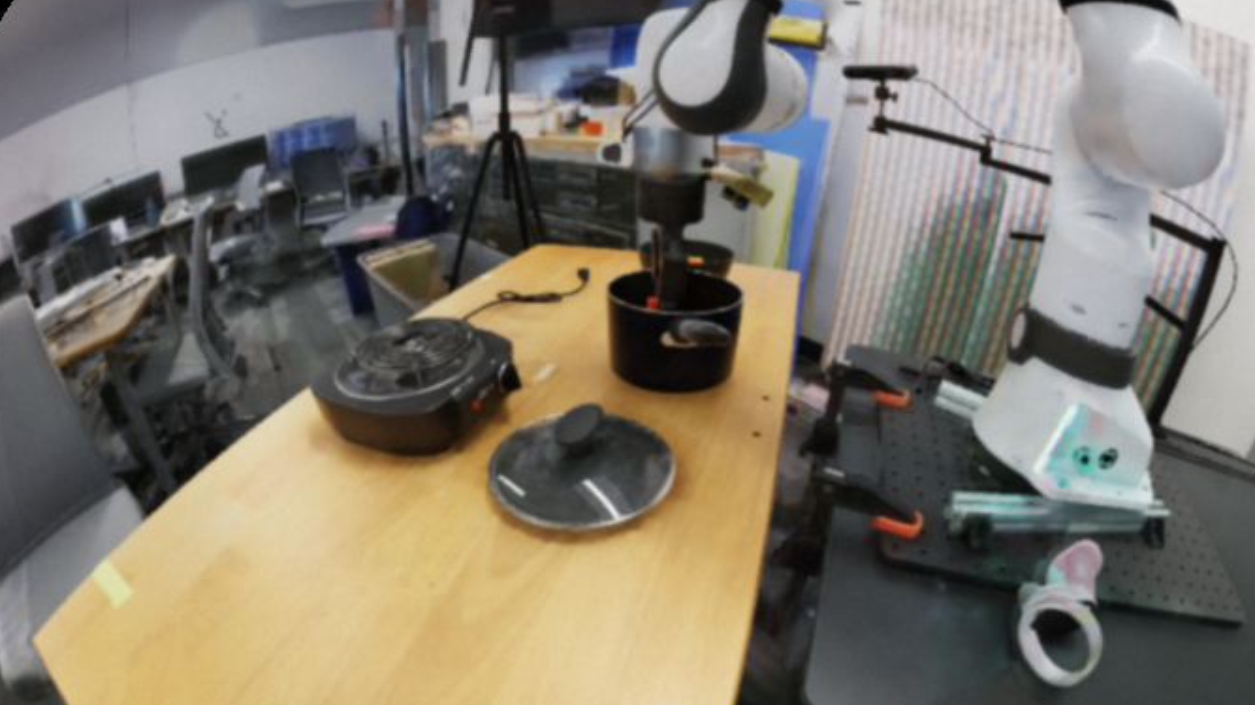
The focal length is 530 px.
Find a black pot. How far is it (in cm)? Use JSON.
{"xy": [644, 356], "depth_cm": 58.4}
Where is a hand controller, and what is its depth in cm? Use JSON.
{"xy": [1065, 593], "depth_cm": 29.5}
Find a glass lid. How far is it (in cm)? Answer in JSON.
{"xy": [604, 478], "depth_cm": 43.8}
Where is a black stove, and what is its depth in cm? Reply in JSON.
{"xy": [429, 378], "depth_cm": 54.6}
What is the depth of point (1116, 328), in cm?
31.8
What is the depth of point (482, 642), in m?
0.328
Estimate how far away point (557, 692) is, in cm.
30.0
